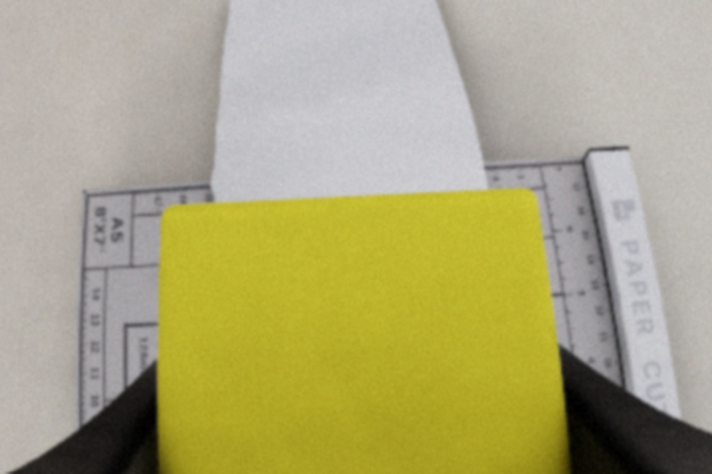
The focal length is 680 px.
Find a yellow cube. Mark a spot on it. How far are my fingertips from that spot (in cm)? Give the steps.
Where the fingertips would meet: pixel (356, 389), depth ≈ 12.7 cm
Yellow cube: pixel (405, 363), depth ≈ 9.7 cm
Ahead = object depth − fingertip depth = 9.7 − 12.7 = -3.0 cm
Right of the fingertips ≈ 0.6 cm
Down from the fingertips ≈ -1.2 cm
Straight-line distance = √(ahead² + right² + down²) = √((-3.0)² + 0.6² + (-1.2)²) = 3.3 cm
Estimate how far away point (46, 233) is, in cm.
29.8
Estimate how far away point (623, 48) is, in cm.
33.3
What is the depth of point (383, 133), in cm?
27.0
